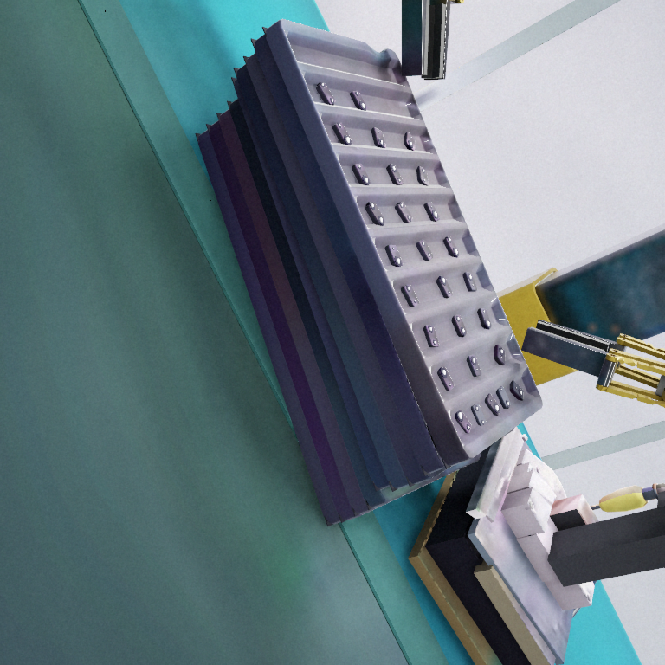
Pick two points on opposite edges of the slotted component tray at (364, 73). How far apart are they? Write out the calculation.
Physical size ≈ 37.1 cm
Opposite edges: (325, 30), (496, 440)
Size in the image = √((496 − 325)² + (440 − 30)²) = 444 px
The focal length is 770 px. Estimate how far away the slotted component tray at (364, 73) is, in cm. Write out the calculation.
Distance from the camera = focal length × physical size ÷ size in the image = 770 × 37.1 ÷ 444 = 64.3 cm
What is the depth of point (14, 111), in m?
0.559
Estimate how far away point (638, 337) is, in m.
1.169
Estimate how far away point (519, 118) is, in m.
2.281
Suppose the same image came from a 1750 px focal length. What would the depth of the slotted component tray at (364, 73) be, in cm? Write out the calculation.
Distance from the camera = focal length × physical size ÷ size in the image = 1750 × 37.1 ÷ 444 = 146.2 cm
